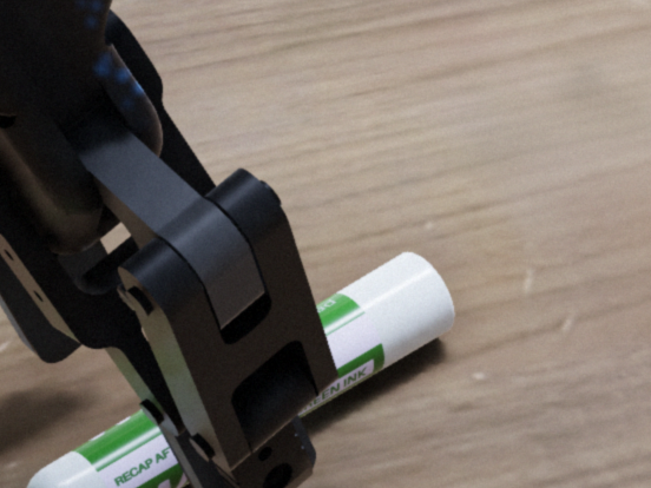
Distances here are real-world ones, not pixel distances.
how far between the spot at pixel (47,325) and the spot at pixel (172,117)
Tell me briefly.
Just about 10.1 cm.
how far between the spot at pixel (136,266) and the spot at pixel (34,65)
Tell me briefly.
Just about 3.4 cm.
how far between the spot at pixel (12,92) and the spot at pixel (109,96)
Tell me briefly.
Just about 1.7 cm.
Say the depth of the spot at pixel (12,92). Answer in a sentence.
It's 42.0 cm away.
Is the spot at pixel (109,96) less than 20 cm away from where the picture was taken?
no
